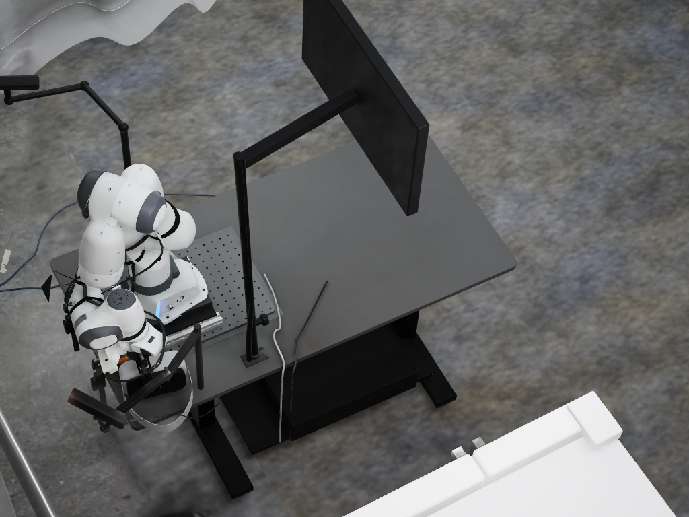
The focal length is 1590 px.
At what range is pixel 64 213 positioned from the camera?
18.303 feet

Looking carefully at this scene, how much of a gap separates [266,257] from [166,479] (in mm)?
889

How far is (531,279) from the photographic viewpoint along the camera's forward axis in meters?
5.506

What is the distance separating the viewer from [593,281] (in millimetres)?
5510

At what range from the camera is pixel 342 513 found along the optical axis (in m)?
4.967

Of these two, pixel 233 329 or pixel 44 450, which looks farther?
pixel 44 450

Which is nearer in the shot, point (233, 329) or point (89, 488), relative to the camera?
point (233, 329)

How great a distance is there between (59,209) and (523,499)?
2790 millimetres

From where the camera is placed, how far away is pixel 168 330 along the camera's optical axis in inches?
171.71

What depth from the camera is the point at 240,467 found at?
4.951 meters

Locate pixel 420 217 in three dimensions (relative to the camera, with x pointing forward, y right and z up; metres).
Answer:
(4.682, 0.225, 0.122)

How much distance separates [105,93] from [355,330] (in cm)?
190.2

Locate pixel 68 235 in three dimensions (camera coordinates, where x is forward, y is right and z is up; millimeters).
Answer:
(5525, -961, 78)

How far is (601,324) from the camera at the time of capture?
541.0cm

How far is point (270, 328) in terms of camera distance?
444.0 centimetres

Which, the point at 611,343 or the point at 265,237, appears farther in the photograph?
the point at 611,343

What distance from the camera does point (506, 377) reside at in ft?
17.308

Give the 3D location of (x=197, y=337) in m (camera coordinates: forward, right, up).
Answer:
(4.079, -0.378, -0.203)

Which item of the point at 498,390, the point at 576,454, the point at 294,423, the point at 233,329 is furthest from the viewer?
the point at 498,390

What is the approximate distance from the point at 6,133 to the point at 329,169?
5.126ft

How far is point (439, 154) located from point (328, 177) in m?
0.349

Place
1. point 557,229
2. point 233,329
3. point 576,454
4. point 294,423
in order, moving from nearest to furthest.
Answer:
point 576,454 < point 233,329 < point 294,423 < point 557,229

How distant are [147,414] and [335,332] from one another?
57.4 centimetres
